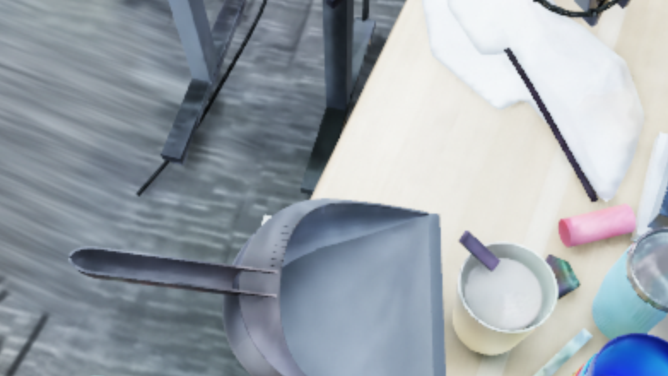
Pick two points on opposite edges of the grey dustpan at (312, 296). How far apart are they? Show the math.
True size ≈ 34.7 cm
Endpoints: (76, 249), (443, 322)
Size in pixels = √((443 - 76)² + (322 - 249)²) = 374 px
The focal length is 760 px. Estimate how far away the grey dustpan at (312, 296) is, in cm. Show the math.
Depth = focal length × true size / size in pixels = 760 × 34.7 / 374 = 70.5 cm
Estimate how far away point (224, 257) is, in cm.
203.4
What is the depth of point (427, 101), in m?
1.009
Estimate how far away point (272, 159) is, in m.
2.141
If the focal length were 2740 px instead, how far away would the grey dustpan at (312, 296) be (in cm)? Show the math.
Depth = focal length × true size / size in pixels = 2740 × 34.7 / 374 = 254.2 cm
